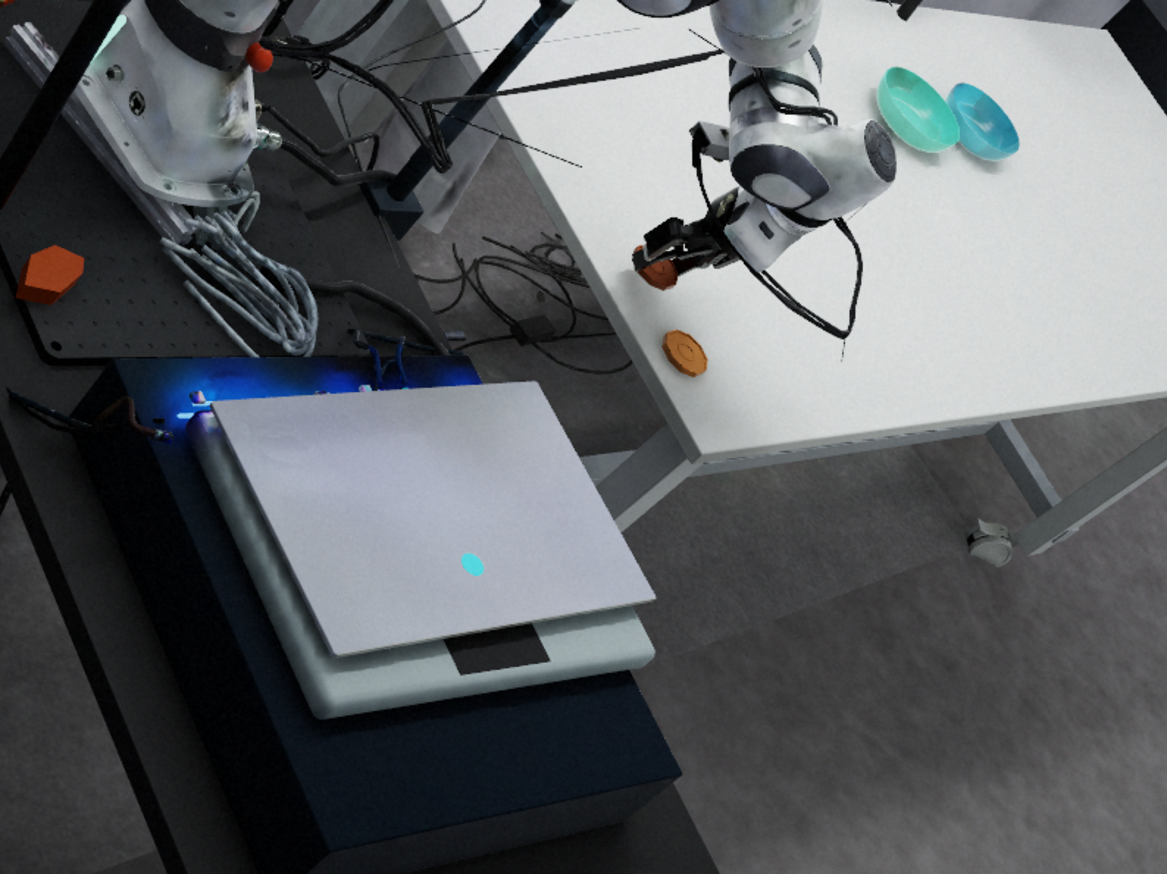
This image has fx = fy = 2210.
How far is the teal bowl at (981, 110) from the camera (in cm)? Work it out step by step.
Actual span ≈ 13.4 cm
Edge pixels: (951, 91), (1008, 157)
Apparent span = √((1008 - 951)² + (157 - 91)²) = 87 px
Depth = focal length · actual span / apparent span = 2210 · 13.4 / 87 = 340.4 cm
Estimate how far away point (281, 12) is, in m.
2.35
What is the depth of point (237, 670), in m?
1.79
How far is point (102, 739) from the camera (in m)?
2.72
